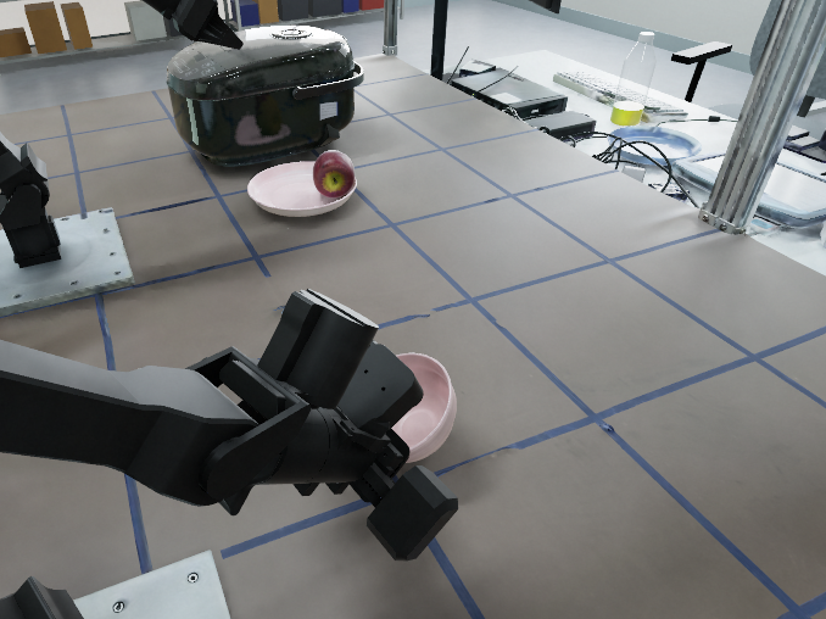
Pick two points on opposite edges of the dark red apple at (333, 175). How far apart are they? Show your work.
Real span ~ 8.1 cm
Edges: (333, 149), (333, 197)
Span in pixels = 197 - 149 = 48 px
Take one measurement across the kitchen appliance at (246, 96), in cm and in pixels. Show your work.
Real span ~ 38.4 cm
Edges: (173, 112), (364, 73)
Span in pixels = sqrt((364 - 173)**2 + (112 - 73)**2) = 195 px
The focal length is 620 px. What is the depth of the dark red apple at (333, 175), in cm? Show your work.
Depth = focal length * real span / span in pixels = 620 * 8.1 / 48 = 104.6 cm
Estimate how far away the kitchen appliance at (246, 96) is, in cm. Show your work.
Depth = focal length * real span / span in pixels = 620 * 38.4 / 195 = 122.1 cm
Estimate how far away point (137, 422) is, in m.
0.30
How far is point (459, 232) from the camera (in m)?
1.01
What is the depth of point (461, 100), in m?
1.52
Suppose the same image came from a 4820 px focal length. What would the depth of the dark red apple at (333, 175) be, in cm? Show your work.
Depth = focal length * real span / span in pixels = 4820 * 8.1 / 48 = 813.4 cm
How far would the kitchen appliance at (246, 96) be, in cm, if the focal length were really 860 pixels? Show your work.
Depth = focal length * real span / span in pixels = 860 * 38.4 / 195 = 169.4 cm
